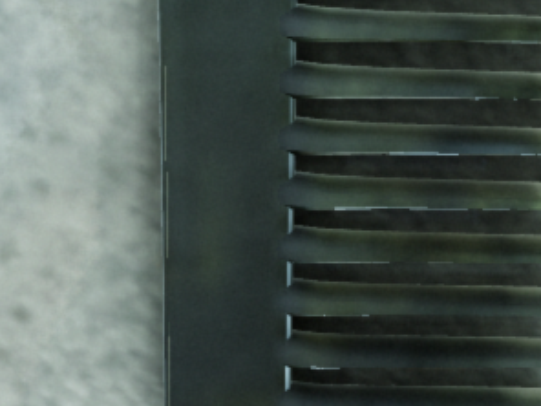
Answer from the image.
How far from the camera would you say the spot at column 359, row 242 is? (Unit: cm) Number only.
19.4
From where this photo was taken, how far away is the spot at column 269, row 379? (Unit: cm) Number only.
20.1
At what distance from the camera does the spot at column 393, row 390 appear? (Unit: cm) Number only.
20.3
